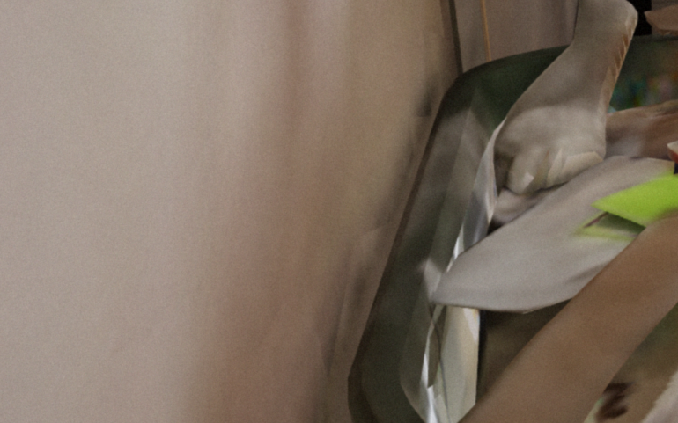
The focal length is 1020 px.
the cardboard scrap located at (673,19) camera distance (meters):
0.451
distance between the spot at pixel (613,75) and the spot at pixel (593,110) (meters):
0.030
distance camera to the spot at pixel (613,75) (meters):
0.460
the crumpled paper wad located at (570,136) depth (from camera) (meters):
0.425
